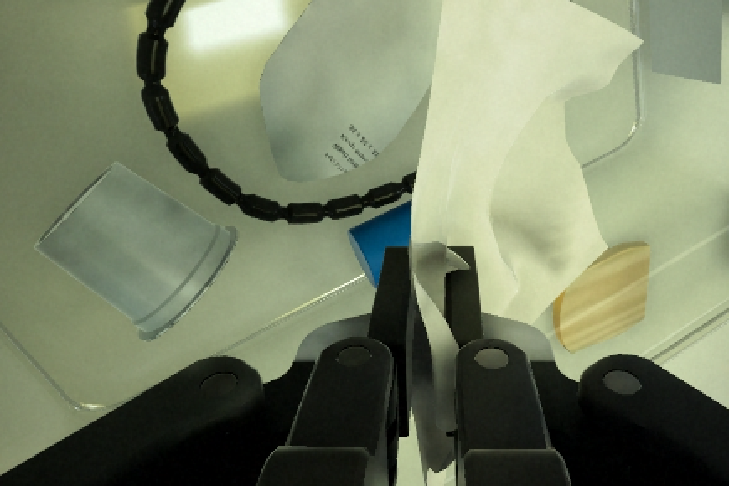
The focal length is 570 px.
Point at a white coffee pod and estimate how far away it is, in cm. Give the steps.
Pixel: (168, 243)
Edge pixels: (97, 294), (177, 200)
Size in the image = √((177 - 97)² + (294 - 200)²) = 123 px
Real size ≈ 3.9 cm
Distance from the camera = focal length · real size / size in the image = 570 · 3.9 / 123 = 18.1 cm
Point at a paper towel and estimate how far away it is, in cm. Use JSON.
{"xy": [515, 37], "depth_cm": 11.5}
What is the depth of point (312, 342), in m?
0.102
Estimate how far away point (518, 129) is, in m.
0.159
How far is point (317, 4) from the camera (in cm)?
21.3
